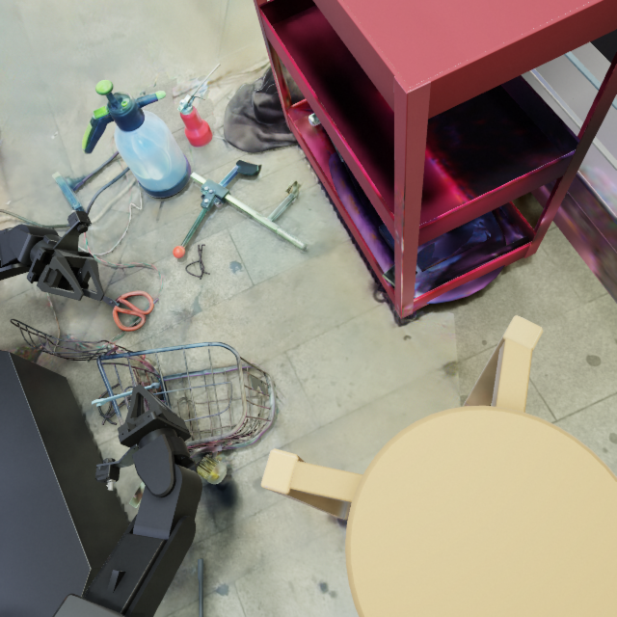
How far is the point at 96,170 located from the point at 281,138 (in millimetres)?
566

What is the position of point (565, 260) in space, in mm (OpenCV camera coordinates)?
(610, -113, 1242)

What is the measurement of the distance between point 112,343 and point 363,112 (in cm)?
69.3

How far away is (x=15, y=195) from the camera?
1.591 m

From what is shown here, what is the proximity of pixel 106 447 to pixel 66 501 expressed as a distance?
278 mm

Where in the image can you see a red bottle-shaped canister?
(202, 132)

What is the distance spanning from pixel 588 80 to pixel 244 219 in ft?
3.021

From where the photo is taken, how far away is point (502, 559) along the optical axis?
1.360ft

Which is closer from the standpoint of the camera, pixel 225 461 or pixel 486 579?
pixel 486 579

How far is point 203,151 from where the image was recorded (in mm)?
1540

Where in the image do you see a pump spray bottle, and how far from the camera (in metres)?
(167, 180), 1.430 metres

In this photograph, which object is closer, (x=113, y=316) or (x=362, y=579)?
(x=362, y=579)

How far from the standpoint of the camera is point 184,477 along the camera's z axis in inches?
28.26

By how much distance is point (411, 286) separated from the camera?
3.395 ft

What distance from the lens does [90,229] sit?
4.927 feet

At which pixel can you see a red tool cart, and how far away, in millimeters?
(396,98), 597 millimeters

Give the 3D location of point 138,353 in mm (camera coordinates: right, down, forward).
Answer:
(-326, 86, 1002)

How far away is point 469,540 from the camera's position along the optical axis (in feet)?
1.389

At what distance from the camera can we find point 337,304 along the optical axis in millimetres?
1288

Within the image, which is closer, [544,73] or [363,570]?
[363,570]
